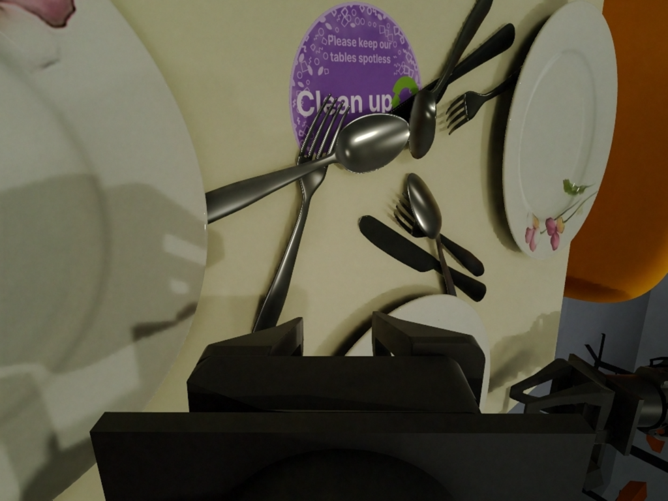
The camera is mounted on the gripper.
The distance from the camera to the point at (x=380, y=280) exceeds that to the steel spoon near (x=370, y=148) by 51 mm.
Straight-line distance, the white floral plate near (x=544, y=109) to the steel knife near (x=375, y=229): 259 mm.
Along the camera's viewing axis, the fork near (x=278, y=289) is 269 mm out.
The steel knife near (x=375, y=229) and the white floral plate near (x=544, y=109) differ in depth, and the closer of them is the steel knife.
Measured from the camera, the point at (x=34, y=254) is 178 mm away.
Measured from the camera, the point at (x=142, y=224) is 194 mm away.
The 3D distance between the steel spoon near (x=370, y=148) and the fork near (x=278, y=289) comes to 118 mm.
